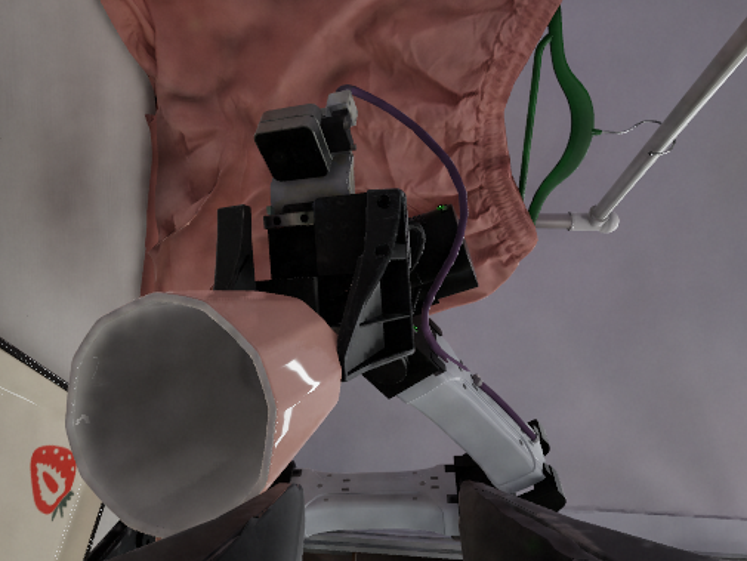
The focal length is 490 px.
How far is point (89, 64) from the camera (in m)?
0.421
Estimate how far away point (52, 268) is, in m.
0.382
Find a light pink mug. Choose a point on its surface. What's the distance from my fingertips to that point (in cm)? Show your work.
Where the fingertips would meet: pixel (376, 475), depth ≈ 10.5 cm
Light pink mug: pixel (234, 390), depth ≈ 26.4 cm
Forward = object depth - fingertip depth = 26.4 - 10.5 = 15.9 cm
Right of the fingertips ≈ -7.0 cm
Down from the fingertips ≈ 1.8 cm
Distance = sqrt(forward^2 + right^2 + down^2) = sqrt(15.9^2 + (-7.0)^2 + 1.8^2) = 17.5 cm
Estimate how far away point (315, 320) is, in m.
0.225
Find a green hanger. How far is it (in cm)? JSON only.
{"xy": [577, 147], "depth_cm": 52.1}
